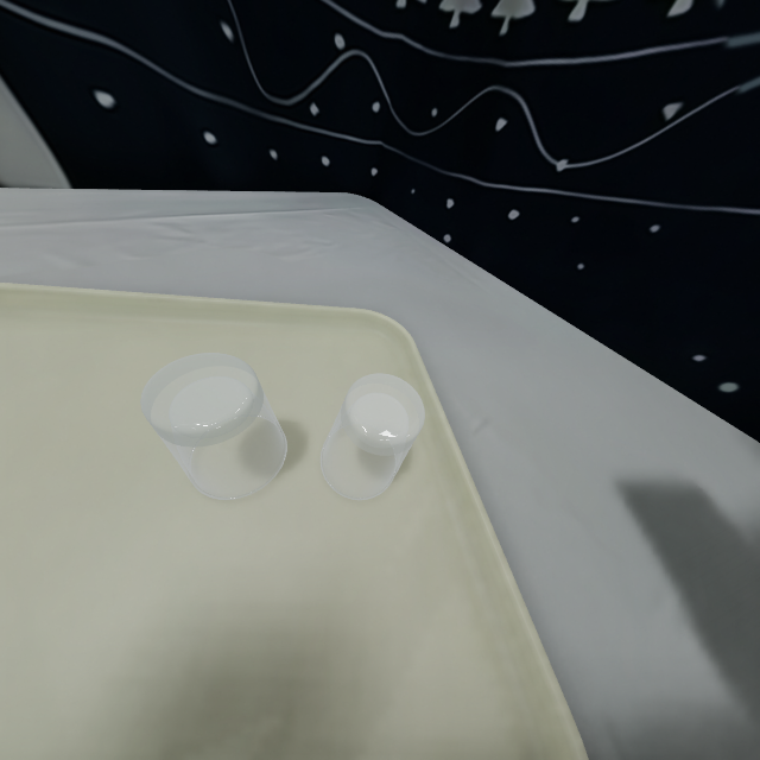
For a 1 centimetre opening, is the clear shot glass at pixel 354,447 narrow enough? -> No
